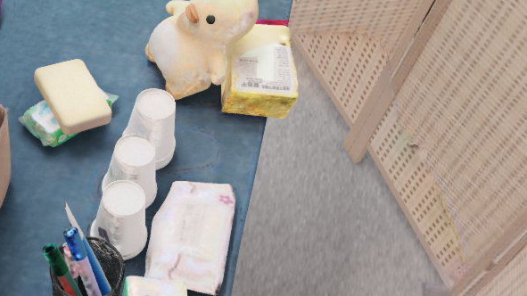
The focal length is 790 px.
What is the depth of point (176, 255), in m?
1.02
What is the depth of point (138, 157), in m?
1.02
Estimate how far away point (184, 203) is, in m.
1.07
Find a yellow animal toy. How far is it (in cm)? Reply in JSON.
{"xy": [200, 49], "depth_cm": 114.0}
